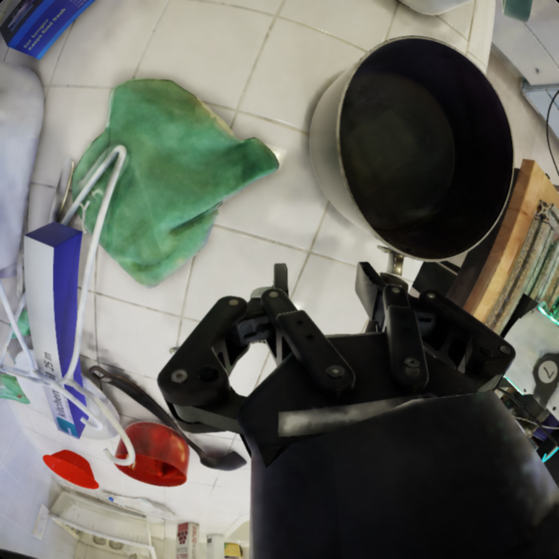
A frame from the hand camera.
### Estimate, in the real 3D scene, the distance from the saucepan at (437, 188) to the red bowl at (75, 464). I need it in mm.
about 799 millimetres

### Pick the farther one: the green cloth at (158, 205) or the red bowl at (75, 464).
the red bowl

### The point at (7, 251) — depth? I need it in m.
about 0.205 metres

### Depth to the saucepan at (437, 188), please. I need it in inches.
about 10.2 inches

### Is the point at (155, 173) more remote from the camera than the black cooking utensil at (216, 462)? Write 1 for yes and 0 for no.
0

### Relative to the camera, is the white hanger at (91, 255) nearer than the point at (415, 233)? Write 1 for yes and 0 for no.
1

